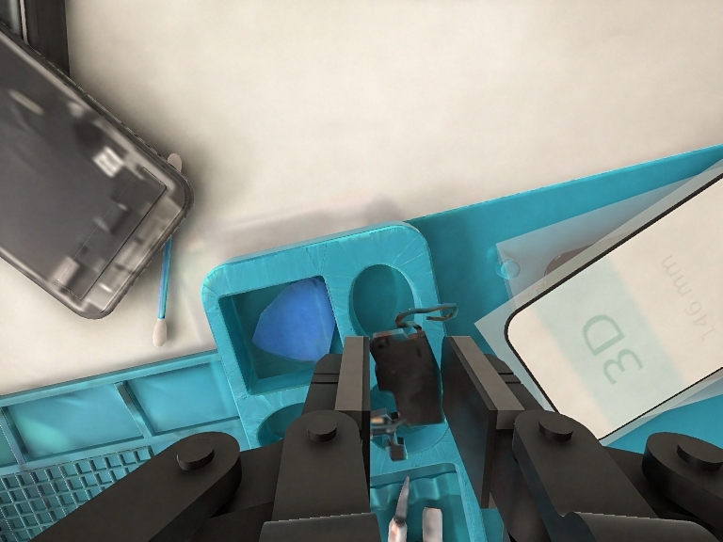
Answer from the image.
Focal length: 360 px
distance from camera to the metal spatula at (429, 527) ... 6.6 inches
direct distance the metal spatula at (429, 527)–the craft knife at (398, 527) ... 0.7 inches
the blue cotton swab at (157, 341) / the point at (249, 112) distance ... 3.9 inches
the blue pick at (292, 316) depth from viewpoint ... 5.8 inches
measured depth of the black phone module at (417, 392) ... 4.1 inches
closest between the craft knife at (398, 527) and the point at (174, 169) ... the point at (174, 169)
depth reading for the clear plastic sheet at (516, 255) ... 5.4 inches
